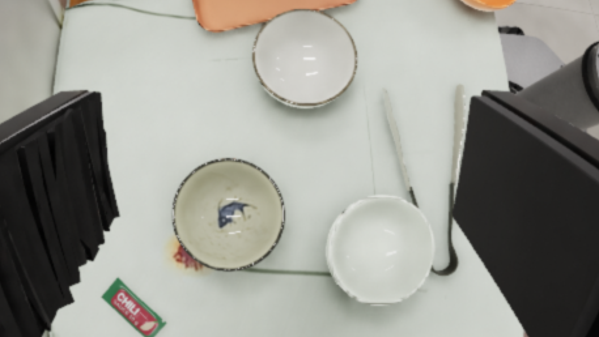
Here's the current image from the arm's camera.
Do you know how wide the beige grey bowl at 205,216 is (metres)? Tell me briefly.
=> The beige grey bowl at 205,216 measures 0.114 metres across.
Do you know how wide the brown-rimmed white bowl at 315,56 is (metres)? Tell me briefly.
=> The brown-rimmed white bowl at 315,56 measures 0.115 metres across.
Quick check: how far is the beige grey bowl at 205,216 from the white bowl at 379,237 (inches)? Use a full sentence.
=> distance from the beige grey bowl at 205,216 to the white bowl at 379,237 is roughly 7.8 inches
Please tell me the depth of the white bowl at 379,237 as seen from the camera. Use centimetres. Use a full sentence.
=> The white bowl at 379,237 appears at a camera distance of 47.0 centimetres.
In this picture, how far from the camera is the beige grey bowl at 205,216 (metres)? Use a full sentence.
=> The beige grey bowl at 205,216 is at a depth of 0.466 metres.
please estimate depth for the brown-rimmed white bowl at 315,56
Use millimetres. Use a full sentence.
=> Looking through the camera, the brown-rimmed white bowl at 315,56 is about 505 millimetres away.
